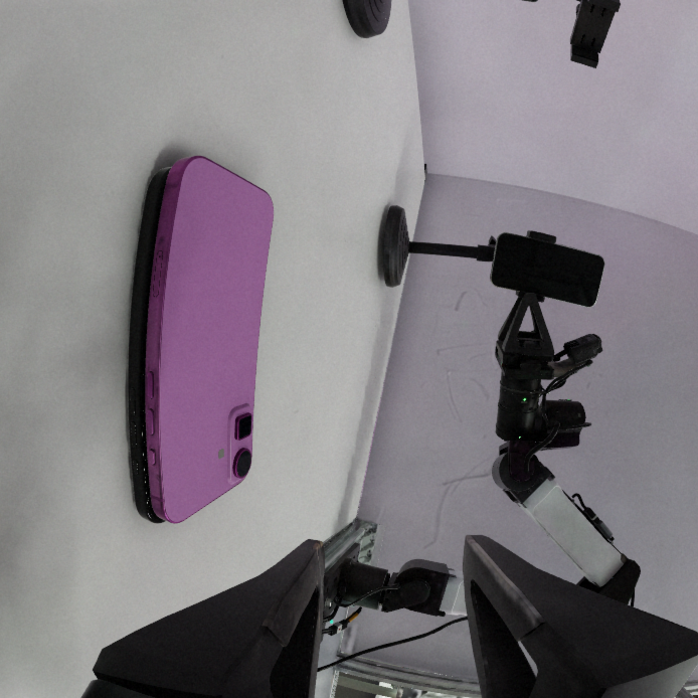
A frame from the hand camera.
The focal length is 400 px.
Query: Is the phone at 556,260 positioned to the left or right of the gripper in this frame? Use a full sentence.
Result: Horizontally, the phone at 556,260 is offset from the gripper to the right.
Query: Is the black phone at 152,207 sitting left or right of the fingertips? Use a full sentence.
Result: The side of the gripper that the black phone at 152,207 is on is the left.
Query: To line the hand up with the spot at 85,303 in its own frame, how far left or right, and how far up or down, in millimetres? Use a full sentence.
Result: In gripper coordinates, pointing the fingers straight at the spot at 85,303 calls for a shift of 101 mm left and 80 mm up.
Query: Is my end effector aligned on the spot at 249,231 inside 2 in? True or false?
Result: False.
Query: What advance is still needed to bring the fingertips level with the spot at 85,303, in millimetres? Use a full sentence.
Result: Depth-wise, along the approach, the spot at 85,303 lies in front of the fingers by 9 mm.
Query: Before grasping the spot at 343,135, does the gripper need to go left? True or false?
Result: True.
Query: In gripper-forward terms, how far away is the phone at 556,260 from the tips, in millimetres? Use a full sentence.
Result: The fingertips would draw even with the phone at 556,260 after a forward move of 377 mm.
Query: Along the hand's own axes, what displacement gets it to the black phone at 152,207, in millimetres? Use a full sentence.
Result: In the end effector's frame, the offset from the fingertips to the black phone at 152,207 is 86 mm left, 111 mm up and 29 mm forward.
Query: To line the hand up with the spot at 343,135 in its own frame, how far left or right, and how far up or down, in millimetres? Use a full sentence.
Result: The sideways and vertical offset from the gripper's axis to the spot at 343,135 is 37 mm left and 210 mm up.
